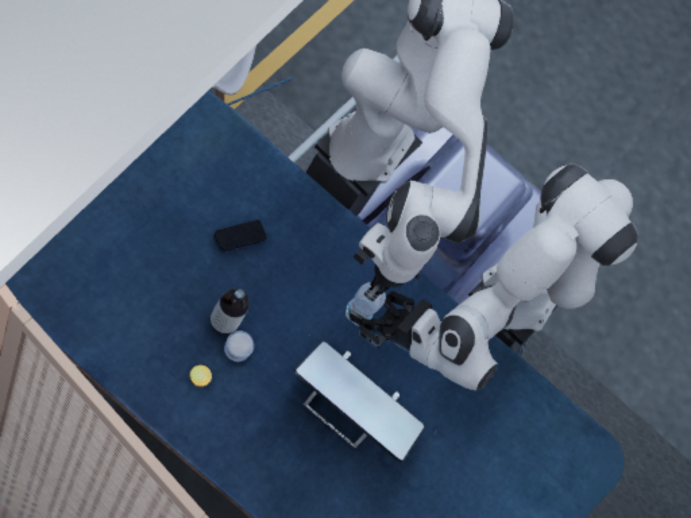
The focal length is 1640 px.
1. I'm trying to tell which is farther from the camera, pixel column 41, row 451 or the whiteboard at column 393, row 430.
The whiteboard at column 393, row 430
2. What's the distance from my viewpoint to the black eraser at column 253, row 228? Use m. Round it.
3.7 meters
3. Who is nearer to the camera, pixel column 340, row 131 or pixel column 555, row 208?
Pixel column 555, row 208
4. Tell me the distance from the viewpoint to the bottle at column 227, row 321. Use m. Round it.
3.6 meters
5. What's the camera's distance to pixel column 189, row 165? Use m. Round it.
3.8 meters
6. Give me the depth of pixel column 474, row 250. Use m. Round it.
4.0 meters
